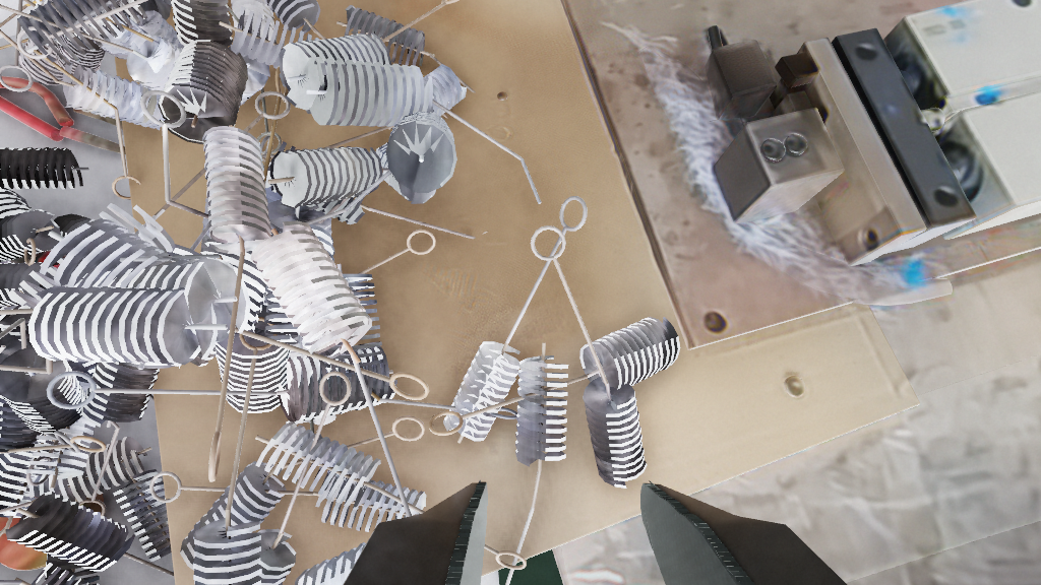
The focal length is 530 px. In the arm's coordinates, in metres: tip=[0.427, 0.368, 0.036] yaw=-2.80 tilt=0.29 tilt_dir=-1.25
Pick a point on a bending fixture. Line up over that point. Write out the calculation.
Bending fixture: pixel (853, 84)
Where the gripper would land: (541, 470)
Error right in the image ~ 0.138 m
Error up in the image ~ 0.160 m
Image right, in the arm's axes = (cos(yaw), sin(yaw)) = (cos(-2.80), sin(-2.80)) = (-0.942, -0.335)
Image up, in the arm's axes = (-sin(yaw), cos(yaw)) = (0.335, -0.942)
Move = error right * image right + error up * image up = 0.138 * (-0.942, -0.335) + 0.160 * (0.335, -0.942) = (-0.076, -0.197) m
Target = tip + move = (0.427, 0.368) + (-0.076, -0.197) = (0.351, 0.171) m
Distance to move = sqrt((-0.076)**2 + (-0.197)**2) = 0.211 m
Lined up already (within 0.02 m)? 0.211 >= 0.02, so no
